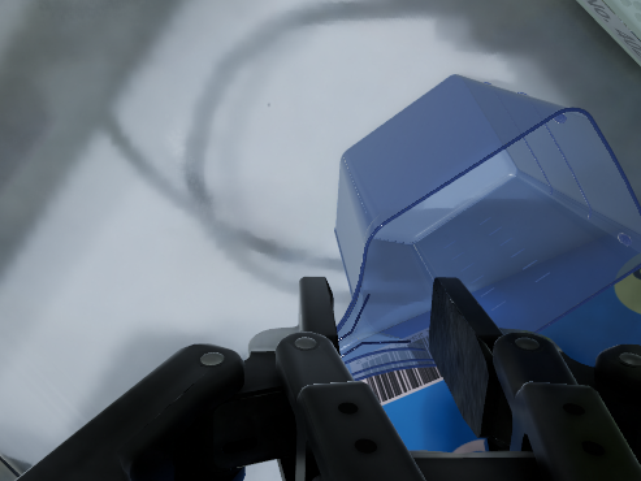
The estimated distance from the surface at [615, 440] to the surface at [490, 479] is 1.8cm.
In this photo, of the surface at [327, 347] and the surface at [273, 463], the more distant one is the surface at [273, 463].
The surface at [76, 25] is at a depth of 18.7cm.
